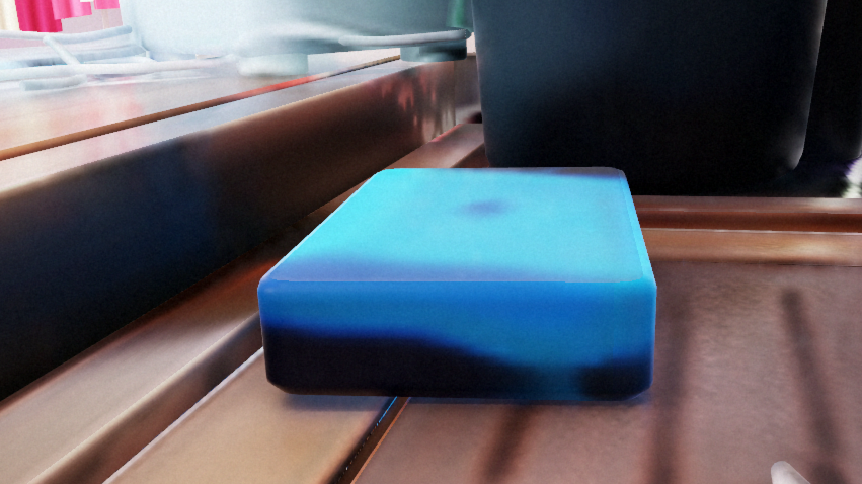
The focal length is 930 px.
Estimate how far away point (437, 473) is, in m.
0.151
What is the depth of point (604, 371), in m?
0.169
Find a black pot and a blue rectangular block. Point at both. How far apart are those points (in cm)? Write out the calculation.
Black pot: pixel (712, 97), depth ~ 35.9 cm
Blue rectangular block: pixel (465, 260), depth ~ 18.3 cm
Gap across the image ~ 12.1 cm
Depth gap = 35.9 - 18.3 = 17.6 cm
Straight-line distance = sqrt(gap across the image**2 + depth gap**2) = sqrt(12.1**2 + 17.6**2) = 21.4 cm
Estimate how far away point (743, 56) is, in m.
0.356
